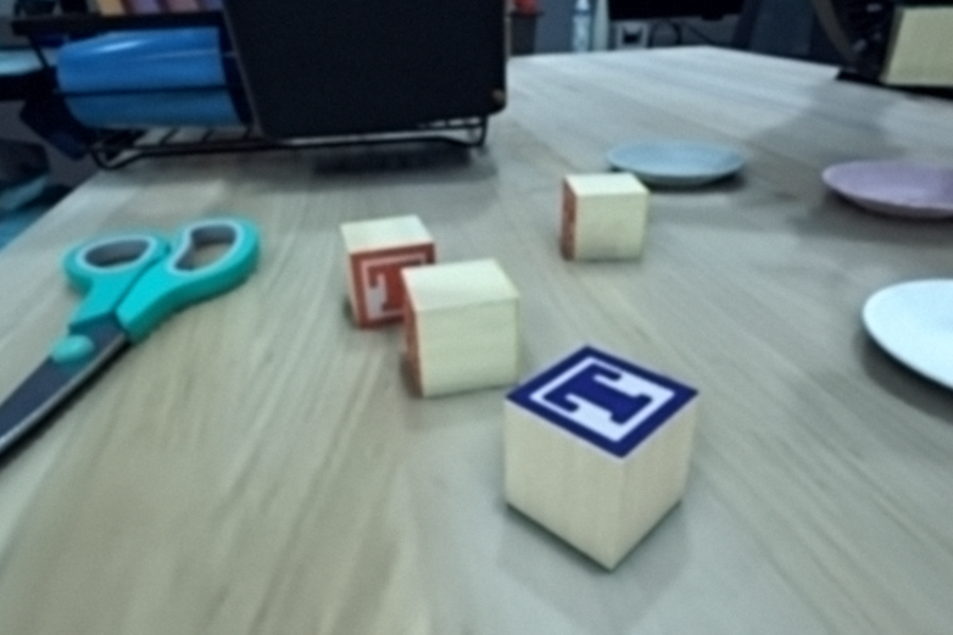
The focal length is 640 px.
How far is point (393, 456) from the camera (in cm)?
16.5
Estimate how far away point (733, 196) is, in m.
0.345
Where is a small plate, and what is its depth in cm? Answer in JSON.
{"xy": [943, 344], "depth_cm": 19.7}
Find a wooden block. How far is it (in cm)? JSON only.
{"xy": [917, 35], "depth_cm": 26.3}
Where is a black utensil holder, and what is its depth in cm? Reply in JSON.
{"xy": [315, 14], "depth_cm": 32.8}
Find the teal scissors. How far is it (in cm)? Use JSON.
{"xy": [101, 317], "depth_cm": 22.4}
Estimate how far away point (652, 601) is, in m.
0.124
